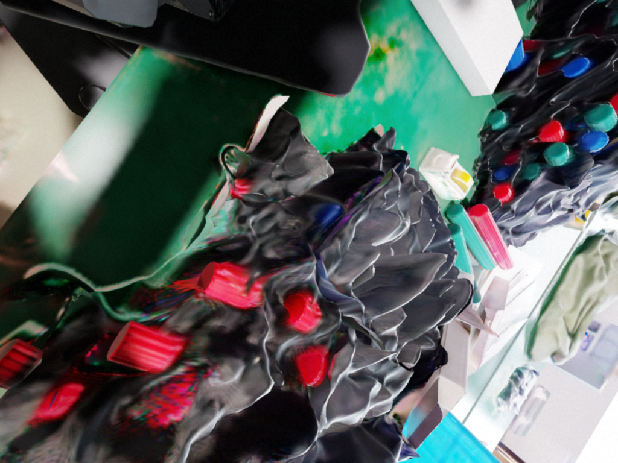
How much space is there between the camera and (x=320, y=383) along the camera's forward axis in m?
0.295

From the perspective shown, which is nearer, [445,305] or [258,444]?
[258,444]

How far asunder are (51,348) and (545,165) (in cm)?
86.1

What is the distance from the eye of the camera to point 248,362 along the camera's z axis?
25.6 centimetres

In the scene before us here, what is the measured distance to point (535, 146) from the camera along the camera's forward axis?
0.574 metres

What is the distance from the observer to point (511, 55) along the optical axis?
0.507 m

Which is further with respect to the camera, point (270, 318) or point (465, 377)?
point (465, 377)

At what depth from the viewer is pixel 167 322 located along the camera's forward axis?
10.84 inches

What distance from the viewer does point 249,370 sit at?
0.259 m

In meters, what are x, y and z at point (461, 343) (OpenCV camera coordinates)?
(0.253, 0.186, 0.446)

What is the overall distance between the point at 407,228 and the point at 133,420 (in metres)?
0.381

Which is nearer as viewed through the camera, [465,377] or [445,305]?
[445,305]

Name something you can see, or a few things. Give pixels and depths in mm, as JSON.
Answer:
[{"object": "white tape dispenser", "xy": [439, 174], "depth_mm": 506}, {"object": "bag", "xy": [379, 231], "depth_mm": 302}, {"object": "large khaki sack", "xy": [580, 295], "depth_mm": 1346}]

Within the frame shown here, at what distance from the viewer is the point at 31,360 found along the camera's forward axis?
0.264 m

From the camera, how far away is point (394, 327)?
0.335m

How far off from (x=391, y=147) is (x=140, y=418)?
46.8cm

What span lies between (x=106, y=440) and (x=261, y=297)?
0.651ft

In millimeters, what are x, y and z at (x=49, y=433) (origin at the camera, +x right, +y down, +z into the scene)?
(-230, 179, 238)
